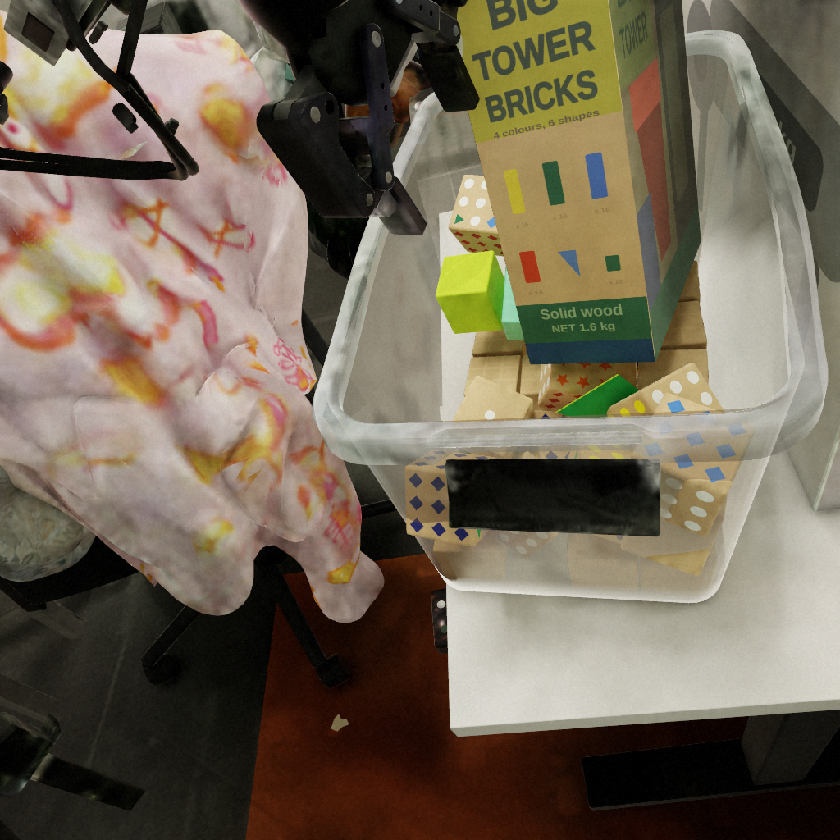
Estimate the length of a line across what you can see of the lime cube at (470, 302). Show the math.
Physical size ≈ 7.6 cm
Endpoints: (467, 253), (473, 332)
Size in pixels = √((473 - 467)² + (332 - 253)²) = 79 px
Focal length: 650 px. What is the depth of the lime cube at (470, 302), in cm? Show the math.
Depth = focal length × physical size / size in pixels = 650 × 7.6 / 79 = 62.5 cm
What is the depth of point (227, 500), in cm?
53.0
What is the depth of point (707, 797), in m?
0.988
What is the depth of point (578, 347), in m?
0.494
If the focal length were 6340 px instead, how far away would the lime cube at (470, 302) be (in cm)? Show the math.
Depth = focal length × physical size / size in pixels = 6340 × 7.6 / 79 = 609.9 cm
